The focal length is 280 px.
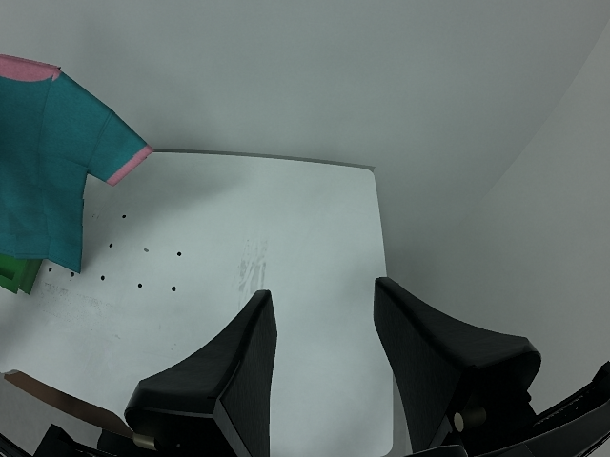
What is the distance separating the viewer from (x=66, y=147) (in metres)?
0.25

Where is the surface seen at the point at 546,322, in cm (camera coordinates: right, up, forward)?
(53.5, -20.8, 44.6)

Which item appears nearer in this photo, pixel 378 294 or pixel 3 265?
pixel 378 294

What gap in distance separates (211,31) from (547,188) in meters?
0.77

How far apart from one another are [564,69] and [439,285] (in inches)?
31.97

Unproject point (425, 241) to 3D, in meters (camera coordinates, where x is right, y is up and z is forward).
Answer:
(0.440, -0.047, 0.975)

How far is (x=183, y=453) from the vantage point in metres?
0.05

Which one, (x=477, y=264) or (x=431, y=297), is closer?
(x=477, y=264)

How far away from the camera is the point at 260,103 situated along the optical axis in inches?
20.79

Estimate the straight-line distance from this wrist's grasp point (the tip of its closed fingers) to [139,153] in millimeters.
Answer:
306

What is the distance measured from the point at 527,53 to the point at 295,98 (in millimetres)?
482

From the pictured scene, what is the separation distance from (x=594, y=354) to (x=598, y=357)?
0.01 meters

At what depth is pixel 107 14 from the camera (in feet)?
1.06

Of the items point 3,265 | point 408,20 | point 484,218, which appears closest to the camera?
point 408,20

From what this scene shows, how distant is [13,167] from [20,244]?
0.654ft

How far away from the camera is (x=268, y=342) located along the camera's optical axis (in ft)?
0.32

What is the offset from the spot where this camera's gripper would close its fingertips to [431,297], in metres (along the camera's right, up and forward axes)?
(0.479, -0.237, 0.889)

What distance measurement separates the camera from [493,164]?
2.039 ft

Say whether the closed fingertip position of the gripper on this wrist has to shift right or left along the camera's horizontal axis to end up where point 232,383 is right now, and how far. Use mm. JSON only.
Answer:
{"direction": "left", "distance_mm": 23}

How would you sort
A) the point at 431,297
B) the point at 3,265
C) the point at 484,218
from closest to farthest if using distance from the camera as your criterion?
the point at 3,265, the point at 484,218, the point at 431,297

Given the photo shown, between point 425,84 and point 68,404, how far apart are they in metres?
1.28

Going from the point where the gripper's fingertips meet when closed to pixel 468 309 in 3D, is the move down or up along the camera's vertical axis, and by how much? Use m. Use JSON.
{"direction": "down", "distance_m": 0.223}

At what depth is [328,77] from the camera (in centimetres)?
47.4

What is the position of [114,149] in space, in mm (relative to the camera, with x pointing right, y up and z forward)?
(-231, 97, 283)

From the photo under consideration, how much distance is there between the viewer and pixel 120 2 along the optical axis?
0.31m

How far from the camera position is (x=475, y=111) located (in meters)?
0.50

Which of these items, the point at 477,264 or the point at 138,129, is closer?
the point at 138,129
